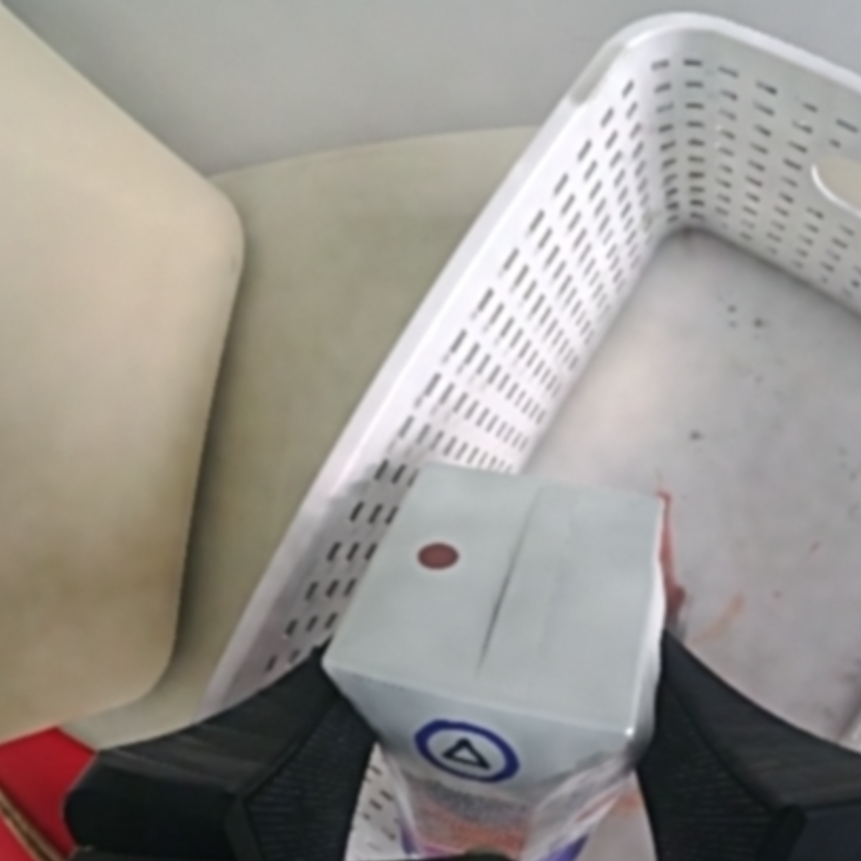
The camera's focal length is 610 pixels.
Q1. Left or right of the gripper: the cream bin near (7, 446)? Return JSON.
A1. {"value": "left"}

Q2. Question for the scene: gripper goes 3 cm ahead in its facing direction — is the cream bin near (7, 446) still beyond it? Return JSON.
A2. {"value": false}

